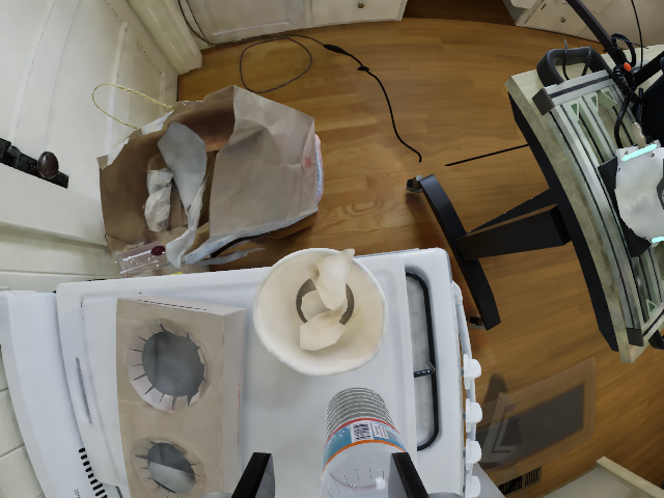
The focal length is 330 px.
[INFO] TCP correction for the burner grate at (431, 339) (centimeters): right 11.5 / up 0.1
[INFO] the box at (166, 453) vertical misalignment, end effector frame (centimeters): down 14.0
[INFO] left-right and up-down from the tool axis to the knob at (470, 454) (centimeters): right 20.2 / down 19.1
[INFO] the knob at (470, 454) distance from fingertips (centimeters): 40.4
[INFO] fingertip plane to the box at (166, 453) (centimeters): 20.6
